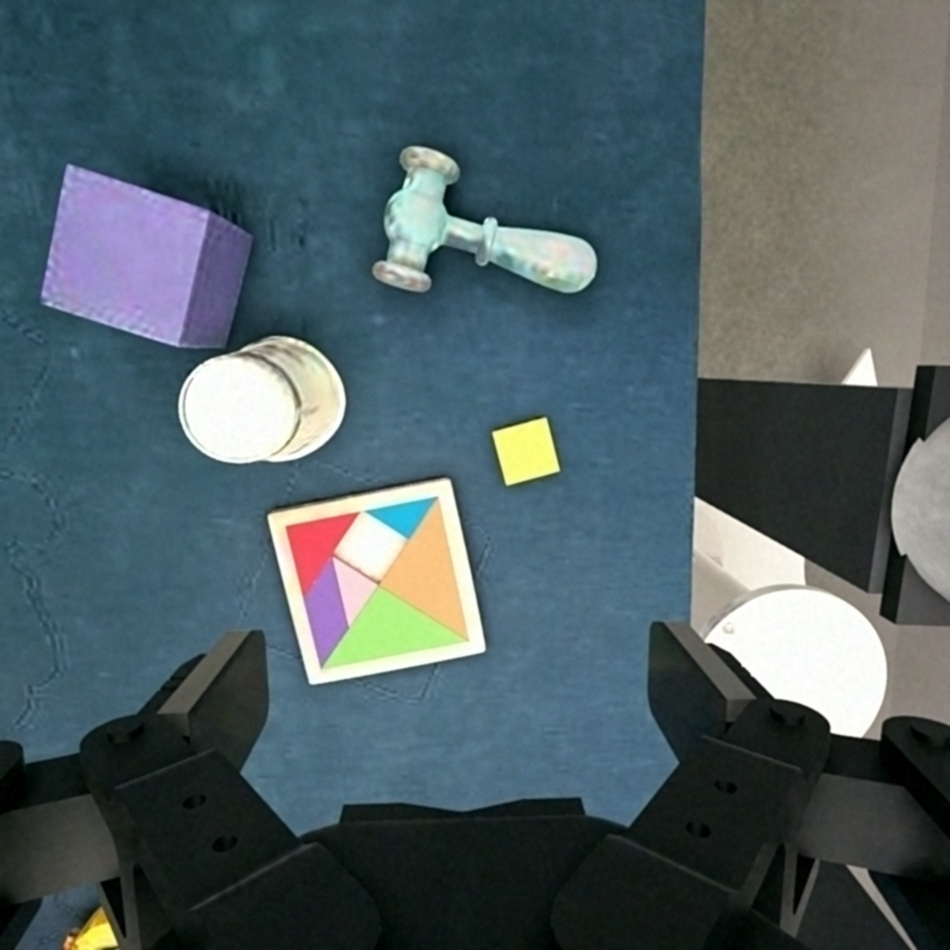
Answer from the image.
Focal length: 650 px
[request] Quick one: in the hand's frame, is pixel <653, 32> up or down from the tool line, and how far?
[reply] 259 millimetres up
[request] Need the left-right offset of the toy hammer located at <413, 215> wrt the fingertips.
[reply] 23 millimetres left
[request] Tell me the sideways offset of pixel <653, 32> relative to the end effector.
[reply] 118 millimetres right
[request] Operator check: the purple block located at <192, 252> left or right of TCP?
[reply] left
